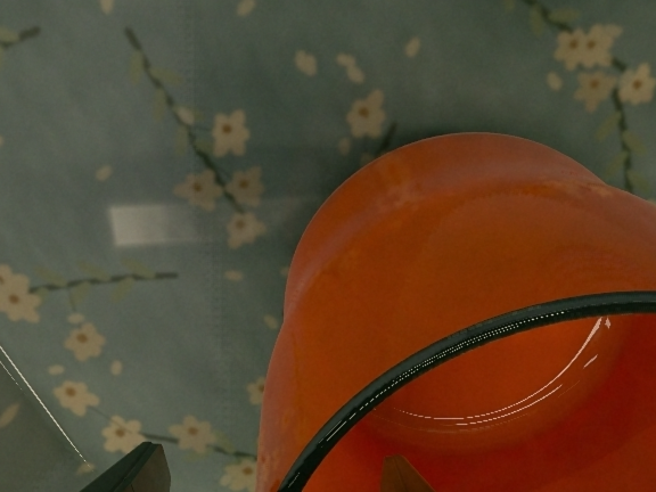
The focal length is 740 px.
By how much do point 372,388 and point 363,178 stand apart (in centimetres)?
7.5

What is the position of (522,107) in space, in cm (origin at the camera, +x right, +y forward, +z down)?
(4.2, 16.1, -3.0)

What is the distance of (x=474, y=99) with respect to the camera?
161 millimetres

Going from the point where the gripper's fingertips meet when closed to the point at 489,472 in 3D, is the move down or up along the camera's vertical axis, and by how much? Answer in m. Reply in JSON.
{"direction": "down", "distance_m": 0.023}

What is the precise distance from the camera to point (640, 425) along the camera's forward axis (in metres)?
0.15

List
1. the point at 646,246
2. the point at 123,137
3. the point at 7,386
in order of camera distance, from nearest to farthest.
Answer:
the point at 646,246, the point at 123,137, the point at 7,386

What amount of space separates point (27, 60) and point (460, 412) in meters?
0.13

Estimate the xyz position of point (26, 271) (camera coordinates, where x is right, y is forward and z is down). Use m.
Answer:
(-0.071, 0.174, 0.006)

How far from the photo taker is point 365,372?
83 millimetres

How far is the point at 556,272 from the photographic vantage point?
8.3 centimetres

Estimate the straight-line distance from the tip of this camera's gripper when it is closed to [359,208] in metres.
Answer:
0.04

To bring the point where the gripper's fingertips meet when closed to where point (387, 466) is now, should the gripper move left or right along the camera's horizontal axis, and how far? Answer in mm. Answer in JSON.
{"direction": "right", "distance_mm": 19}

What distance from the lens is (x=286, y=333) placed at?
4.57 inches

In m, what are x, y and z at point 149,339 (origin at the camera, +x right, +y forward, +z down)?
(-0.044, 0.181, 0.023)

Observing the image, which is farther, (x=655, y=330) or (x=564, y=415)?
(x=564, y=415)

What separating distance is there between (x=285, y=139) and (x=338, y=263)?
57mm

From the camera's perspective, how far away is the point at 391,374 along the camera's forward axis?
0.08m

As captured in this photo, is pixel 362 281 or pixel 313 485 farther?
pixel 313 485

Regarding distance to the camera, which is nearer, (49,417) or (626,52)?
(626,52)

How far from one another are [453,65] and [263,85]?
0.134 ft

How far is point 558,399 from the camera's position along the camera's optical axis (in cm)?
17.9

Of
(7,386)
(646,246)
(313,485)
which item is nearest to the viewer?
(646,246)

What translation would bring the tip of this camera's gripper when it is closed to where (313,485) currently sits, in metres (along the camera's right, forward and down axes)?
(0.007, 0.026, 0.017)

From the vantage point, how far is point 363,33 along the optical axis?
0.15 meters

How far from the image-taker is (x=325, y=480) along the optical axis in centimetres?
14.7

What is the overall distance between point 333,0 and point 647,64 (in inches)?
2.70

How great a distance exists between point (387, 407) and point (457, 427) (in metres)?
0.02
